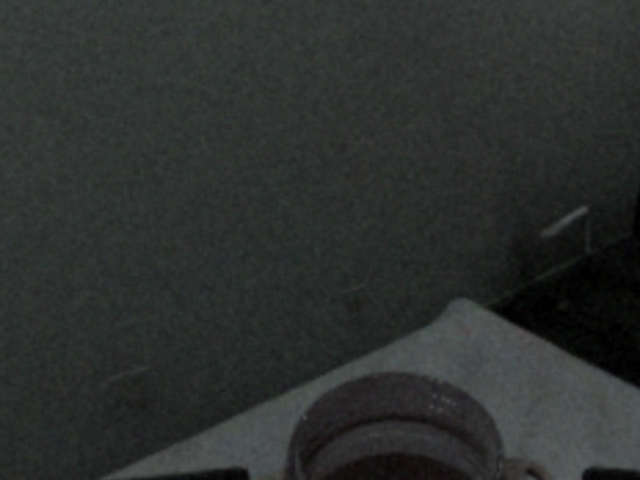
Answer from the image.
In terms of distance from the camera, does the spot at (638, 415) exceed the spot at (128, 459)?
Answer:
No
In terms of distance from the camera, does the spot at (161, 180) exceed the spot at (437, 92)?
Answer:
No
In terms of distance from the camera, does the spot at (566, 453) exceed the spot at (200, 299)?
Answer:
No
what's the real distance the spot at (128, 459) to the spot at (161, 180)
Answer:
Around 72.2 centimetres
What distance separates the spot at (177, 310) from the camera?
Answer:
Around 113.9 centimetres
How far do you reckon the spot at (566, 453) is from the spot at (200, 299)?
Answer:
Around 98.0 centimetres
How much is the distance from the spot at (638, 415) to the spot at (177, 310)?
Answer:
Around 102.0 centimetres
